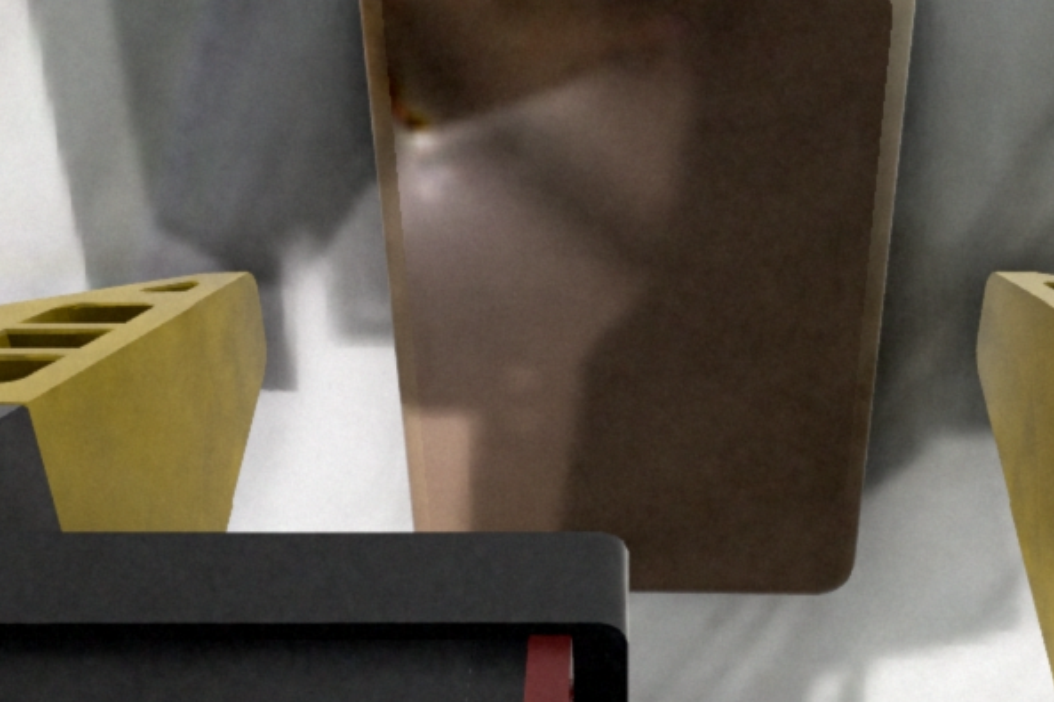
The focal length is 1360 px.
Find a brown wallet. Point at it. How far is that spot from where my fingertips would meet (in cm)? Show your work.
Where the fingertips would meet: at (621, 313), depth ≈ 17.7 cm
Brown wallet: at (642, 118), depth ≈ 15.8 cm
Ahead = object depth - fingertip depth = 15.8 - 17.7 = -1.9 cm
Right of the fingertips ≈ 0.2 cm
Down from the fingertips ≈ -2.4 cm
Distance = √(ahead² + right² + down²) = √((-1.9)² + 0.2² + (-2.4)²) = 3.1 cm
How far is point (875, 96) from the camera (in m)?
0.156
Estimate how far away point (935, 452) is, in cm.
19.7
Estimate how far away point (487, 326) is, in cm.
17.2
